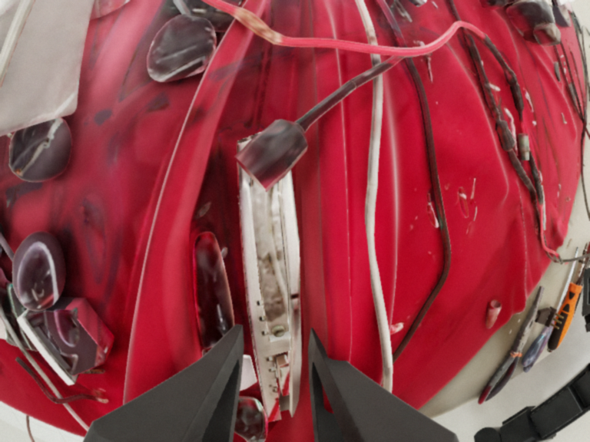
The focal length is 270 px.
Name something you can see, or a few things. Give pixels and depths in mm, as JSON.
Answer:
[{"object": "long narrow strip", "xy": [277, 281], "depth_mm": 108}, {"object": "red wire", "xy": [271, 36], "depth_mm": 72}, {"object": "white cable", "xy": [389, 372], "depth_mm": 78}]

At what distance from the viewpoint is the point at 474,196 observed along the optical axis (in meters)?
0.15

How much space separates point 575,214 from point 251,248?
1.342 feet

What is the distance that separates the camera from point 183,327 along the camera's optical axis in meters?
0.09

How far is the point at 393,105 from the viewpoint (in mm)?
111

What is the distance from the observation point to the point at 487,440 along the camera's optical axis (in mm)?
325

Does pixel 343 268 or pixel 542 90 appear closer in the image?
pixel 343 268

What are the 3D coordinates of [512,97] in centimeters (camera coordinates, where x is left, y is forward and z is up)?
(-16.6, 14.1, 9.5)

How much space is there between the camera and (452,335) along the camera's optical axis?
17.4 cm

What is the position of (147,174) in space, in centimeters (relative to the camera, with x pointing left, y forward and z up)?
(6.2, 9.9, 2.0)

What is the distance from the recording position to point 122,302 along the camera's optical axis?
0.11 meters

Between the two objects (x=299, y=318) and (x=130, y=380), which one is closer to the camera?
(x=130, y=380)

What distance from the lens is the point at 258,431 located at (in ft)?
0.40

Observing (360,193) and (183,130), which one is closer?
(183,130)

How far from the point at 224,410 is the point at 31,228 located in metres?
0.12

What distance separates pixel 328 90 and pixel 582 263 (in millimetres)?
481

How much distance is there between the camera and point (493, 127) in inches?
5.52

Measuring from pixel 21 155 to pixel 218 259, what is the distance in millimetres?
97
